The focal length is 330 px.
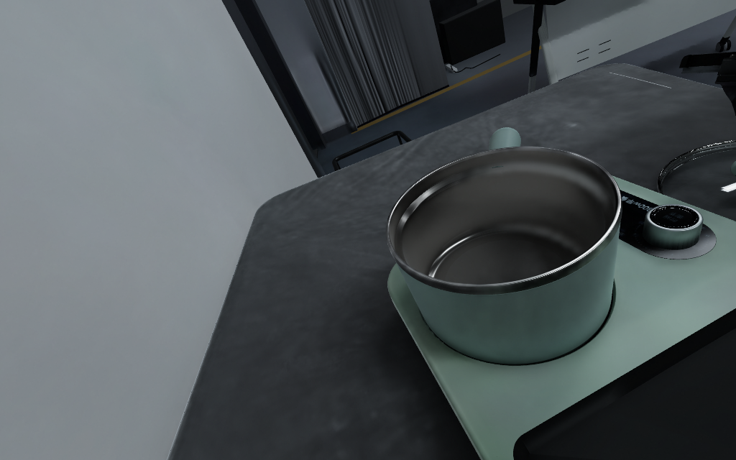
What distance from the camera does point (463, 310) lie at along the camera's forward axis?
0.209m

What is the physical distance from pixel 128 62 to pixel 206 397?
0.518m

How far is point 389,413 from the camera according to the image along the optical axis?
297mm

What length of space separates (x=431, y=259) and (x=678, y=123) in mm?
410

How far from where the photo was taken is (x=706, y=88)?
1.570 ft

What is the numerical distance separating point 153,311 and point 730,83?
0.636 m

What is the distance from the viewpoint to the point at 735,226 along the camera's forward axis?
0.249 metres

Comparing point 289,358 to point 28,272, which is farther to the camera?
point 289,358

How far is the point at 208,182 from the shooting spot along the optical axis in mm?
621

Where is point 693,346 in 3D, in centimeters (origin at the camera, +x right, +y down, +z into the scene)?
(20.6, 7.3, 20.9)

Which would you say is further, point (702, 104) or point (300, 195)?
point (300, 195)

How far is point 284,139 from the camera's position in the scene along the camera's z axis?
46.22 inches

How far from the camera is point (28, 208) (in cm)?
31.3

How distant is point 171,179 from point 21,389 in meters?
0.334

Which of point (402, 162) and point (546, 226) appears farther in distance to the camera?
point (402, 162)

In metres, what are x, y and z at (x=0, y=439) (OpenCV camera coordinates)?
(-0.268, 0.153, 0.241)

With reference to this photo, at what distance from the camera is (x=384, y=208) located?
1.825ft
